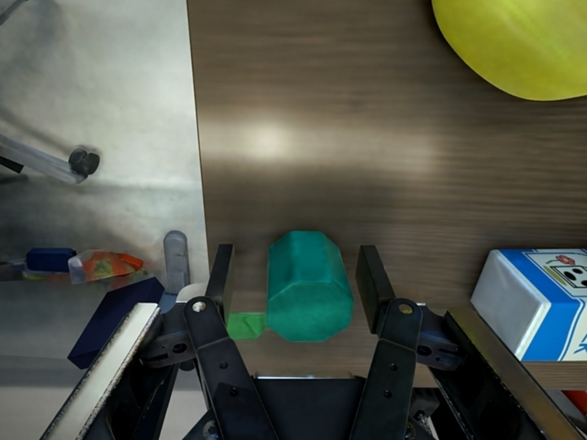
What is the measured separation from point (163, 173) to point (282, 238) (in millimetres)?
801

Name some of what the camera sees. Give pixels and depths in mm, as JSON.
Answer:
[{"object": "green block", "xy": [297, 307], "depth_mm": 144}]

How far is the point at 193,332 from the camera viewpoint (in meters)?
0.109

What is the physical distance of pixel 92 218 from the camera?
0.939 meters

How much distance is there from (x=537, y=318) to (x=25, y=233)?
1.220 m

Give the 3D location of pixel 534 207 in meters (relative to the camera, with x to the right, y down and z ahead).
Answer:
(0.119, -0.006, 0.171)

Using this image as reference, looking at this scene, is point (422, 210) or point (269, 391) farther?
point (422, 210)

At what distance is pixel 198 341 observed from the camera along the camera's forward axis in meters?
0.106

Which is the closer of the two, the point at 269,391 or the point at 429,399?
the point at 269,391

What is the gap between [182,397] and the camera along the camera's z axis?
56.00 inches

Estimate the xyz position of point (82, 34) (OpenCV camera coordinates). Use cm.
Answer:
(-46.5, -40.9, 70.0)

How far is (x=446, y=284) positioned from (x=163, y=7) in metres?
0.781

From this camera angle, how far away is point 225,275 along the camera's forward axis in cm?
13.8

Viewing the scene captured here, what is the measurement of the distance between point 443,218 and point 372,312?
0.219 feet

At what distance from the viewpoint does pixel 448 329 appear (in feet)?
0.385

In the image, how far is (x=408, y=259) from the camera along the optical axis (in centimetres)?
18.5

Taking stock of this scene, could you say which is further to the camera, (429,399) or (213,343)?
(429,399)

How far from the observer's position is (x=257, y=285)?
0.190m
